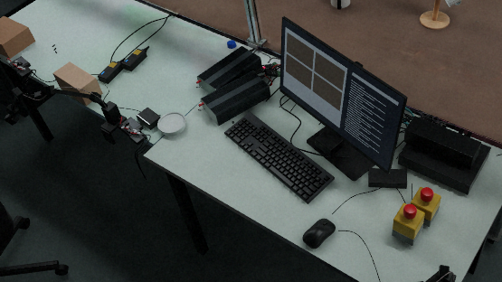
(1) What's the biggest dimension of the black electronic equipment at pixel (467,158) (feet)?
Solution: 0.9 feet
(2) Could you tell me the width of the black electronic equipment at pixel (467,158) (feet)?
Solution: 0.6 feet
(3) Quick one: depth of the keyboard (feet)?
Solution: 6.3 feet
